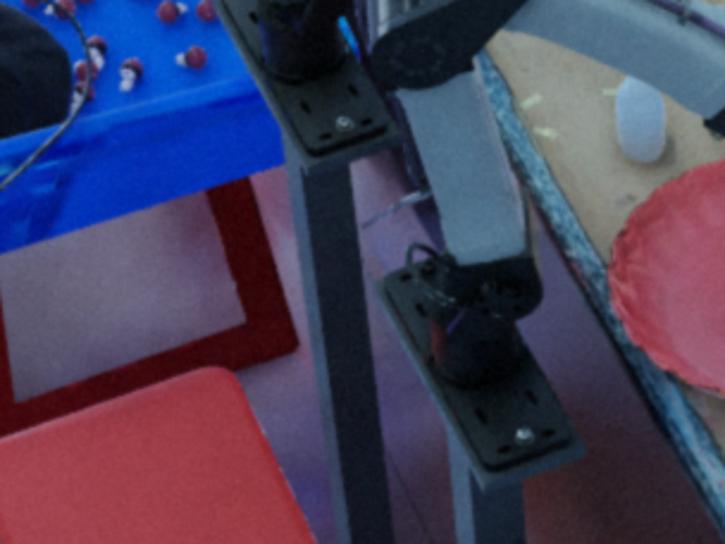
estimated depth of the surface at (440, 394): 265 centimetres
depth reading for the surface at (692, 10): 239 centimetres
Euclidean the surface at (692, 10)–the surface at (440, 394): 40 centimetres
